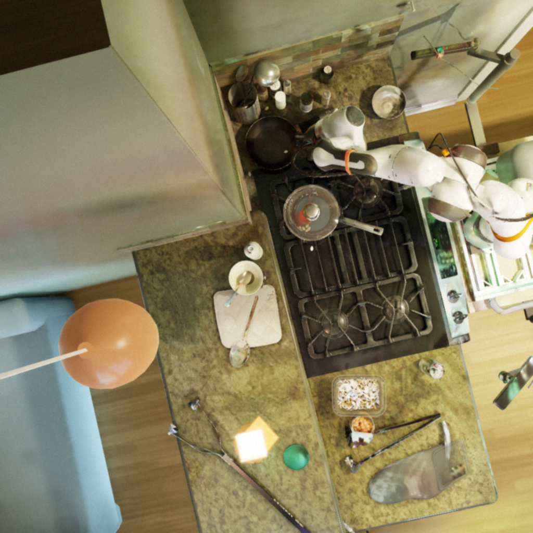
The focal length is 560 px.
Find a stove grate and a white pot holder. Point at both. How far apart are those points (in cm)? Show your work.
Stove grate: at (288, 256), depth: about 203.9 cm
White pot holder: at (243, 304), depth: about 189.1 cm
Offset across the image: about 22.7 cm
Depth offset = 203.9 - 189.1 = 14.8 cm
Distance = sqrt(offset across the image^2 + depth offset^2) = sqrt(22.7^2 + 14.8^2) = 27.1 cm
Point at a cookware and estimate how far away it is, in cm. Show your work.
Location: (314, 203)
Edge pixels: (291, 192), (331, 232)
Size in pixels = sqrt((331 - 291)^2 + (232 - 192)^2) = 57 px
Physical size: about 19.3 cm
Depth = focal length * physical size / size in pixels = 560 * 19.3 / 57 = 189.6 cm
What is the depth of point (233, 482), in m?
1.884
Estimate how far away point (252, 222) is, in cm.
190.8
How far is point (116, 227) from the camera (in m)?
1.437
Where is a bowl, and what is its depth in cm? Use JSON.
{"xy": [241, 266], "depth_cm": 187.9}
